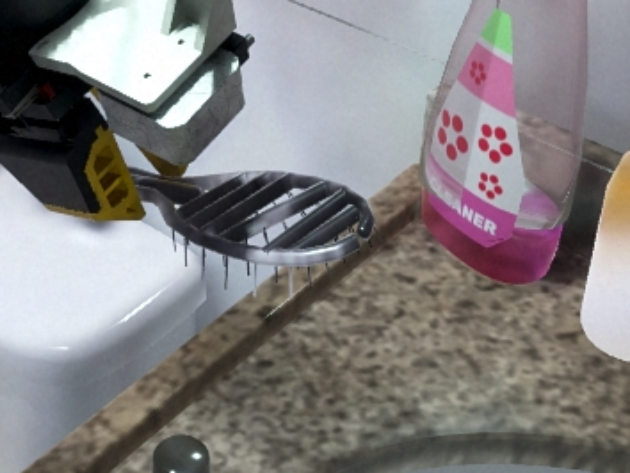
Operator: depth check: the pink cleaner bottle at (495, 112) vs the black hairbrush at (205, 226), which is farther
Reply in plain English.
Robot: the pink cleaner bottle
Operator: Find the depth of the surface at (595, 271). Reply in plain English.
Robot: Estimated at 65 cm.
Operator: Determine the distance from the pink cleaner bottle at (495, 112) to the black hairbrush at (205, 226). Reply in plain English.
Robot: Roughly 17 cm in a straight line.
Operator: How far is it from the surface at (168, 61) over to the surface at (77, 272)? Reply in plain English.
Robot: Roughly 46 cm in a straight line.
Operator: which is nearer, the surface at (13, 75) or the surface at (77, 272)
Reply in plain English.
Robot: Should be the surface at (13, 75).
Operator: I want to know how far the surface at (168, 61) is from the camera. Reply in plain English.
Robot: Depth: 50 cm.
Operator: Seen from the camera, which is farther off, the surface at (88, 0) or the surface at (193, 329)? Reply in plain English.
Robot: Probably the surface at (193, 329).
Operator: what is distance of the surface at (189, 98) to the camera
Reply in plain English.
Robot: Approximately 50 cm.
